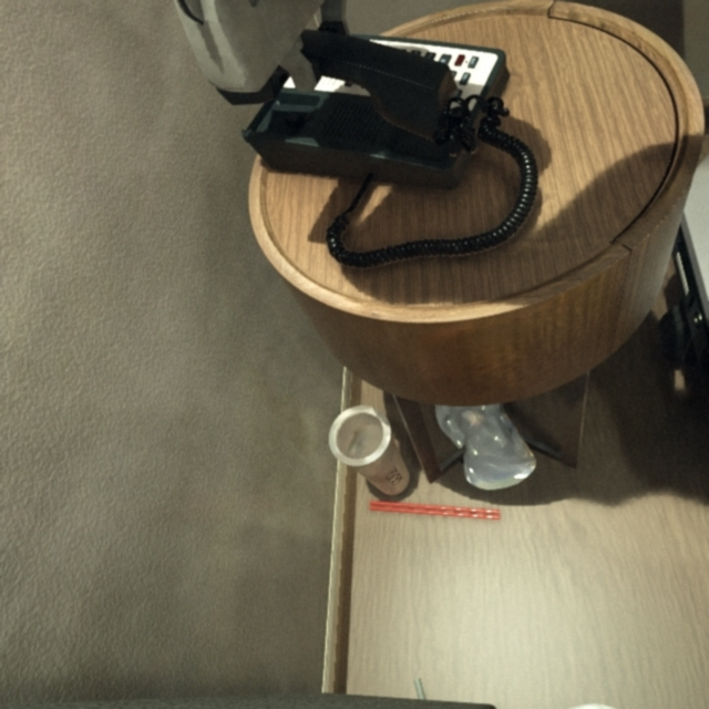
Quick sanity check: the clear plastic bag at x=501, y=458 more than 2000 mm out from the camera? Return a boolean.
False
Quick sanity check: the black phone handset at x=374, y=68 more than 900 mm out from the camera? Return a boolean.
False
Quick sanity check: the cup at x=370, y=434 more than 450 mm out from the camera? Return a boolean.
True
